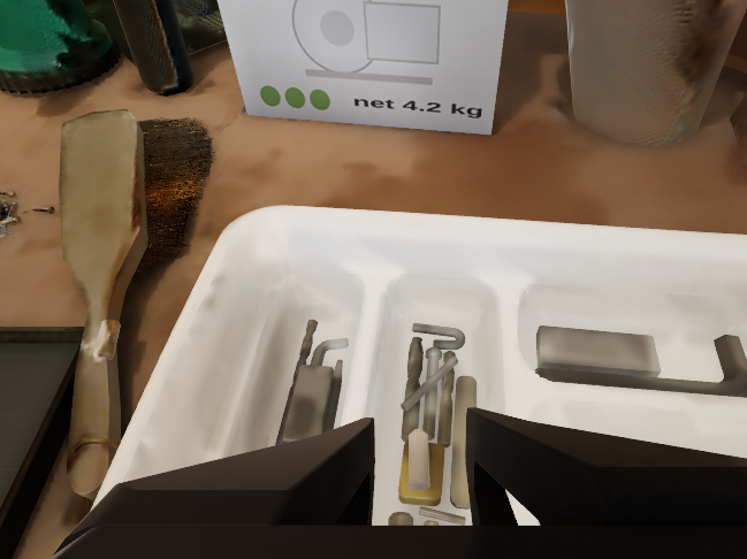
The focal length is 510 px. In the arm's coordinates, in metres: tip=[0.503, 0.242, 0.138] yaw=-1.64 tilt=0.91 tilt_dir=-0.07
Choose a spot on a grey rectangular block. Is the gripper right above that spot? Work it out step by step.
Grey rectangular block: pixel (306, 397)
Going straight down, the gripper lands at: (413, 558)
Error right in the picture ≈ -0.052 m
Error up in the picture ≈ 0.068 m
Picture right, in the arm's axes = (cos(yaw), sin(yaw)) = (cos(-1.64), sin(-1.64)) = (-0.069, -0.998)
Picture up, in the arm's axes = (-sin(yaw), cos(yaw)) = (0.998, -0.069)
Move = error right × picture right + error up × picture up = -0.052 × (-0.069, -0.998) + 0.068 × (0.998, -0.069) = (0.071, 0.047) m
Target = tip + move = (0.503, 0.242) + (0.071, 0.047) = (0.574, 0.289) m
Length of the move = √(0.071² + 0.047²) = 0.085 m
Lined up (within 0.02 m)? 0.085 ≥ 0.02, so no
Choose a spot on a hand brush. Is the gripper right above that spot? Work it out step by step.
Hand brush: pixel (146, 213)
Going straight down, the gripper lands at: (413, 558)
Error right in the picture ≈ -0.165 m
Error up in the picture ≈ 0.188 m
Picture right, in the arm's axes = (cos(yaw), sin(yaw)) = (cos(-1.64), sin(-1.64)) = (-0.069, -0.998)
Picture up, in the arm's axes = (-sin(yaw), cos(yaw)) = (0.998, -0.069)
Move = error right × picture right + error up × picture up = -0.165 × (-0.069, -0.998) + 0.188 × (0.998, -0.069) = (0.199, 0.152) m
Target = tip + move = (0.503, 0.242) + (0.199, 0.152) = (0.702, 0.394) m
Length of the move = √(0.199² + 0.152²) = 0.250 m
Lined up (within 0.02 m)? 0.250 ≥ 0.02, so no
